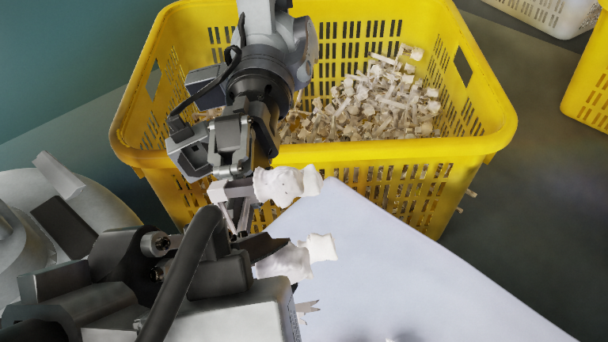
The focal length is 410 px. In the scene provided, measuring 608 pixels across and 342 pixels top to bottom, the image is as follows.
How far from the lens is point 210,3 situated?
42.46 inches

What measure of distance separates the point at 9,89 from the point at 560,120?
1917mm

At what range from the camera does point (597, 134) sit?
125.7 centimetres

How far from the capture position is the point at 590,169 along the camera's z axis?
116.5cm

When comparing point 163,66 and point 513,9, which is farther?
point 513,9

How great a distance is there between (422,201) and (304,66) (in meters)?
0.52

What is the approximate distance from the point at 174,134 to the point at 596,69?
124.6cm

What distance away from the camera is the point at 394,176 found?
0.79 metres

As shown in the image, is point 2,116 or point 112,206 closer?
point 112,206

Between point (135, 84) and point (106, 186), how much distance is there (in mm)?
478

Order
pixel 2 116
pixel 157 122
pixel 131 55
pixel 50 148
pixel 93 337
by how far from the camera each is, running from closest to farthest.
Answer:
pixel 93 337, pixel 157 122, pixel 50 148, pixel 2 116, pixel 131 55

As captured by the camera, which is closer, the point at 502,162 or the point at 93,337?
the point at 93,337

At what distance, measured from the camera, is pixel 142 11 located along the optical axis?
1890mm

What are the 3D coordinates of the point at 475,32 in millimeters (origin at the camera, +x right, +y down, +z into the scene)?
(693, -562, 1665)

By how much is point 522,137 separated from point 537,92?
249mm

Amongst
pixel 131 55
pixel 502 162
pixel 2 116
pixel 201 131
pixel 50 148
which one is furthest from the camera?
pixel 131 55

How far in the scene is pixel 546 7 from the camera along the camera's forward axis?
62.56 inches

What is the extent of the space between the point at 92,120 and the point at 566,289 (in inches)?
57.27

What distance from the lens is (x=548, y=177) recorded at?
1.15 metres

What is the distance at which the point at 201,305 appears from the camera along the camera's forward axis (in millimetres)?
123

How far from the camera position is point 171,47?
1059 millimetres

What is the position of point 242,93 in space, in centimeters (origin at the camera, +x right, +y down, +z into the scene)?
(-6.2, -7.9, 41.8)

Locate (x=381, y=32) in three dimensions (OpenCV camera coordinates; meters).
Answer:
(0.320, -0.571, 1.693)
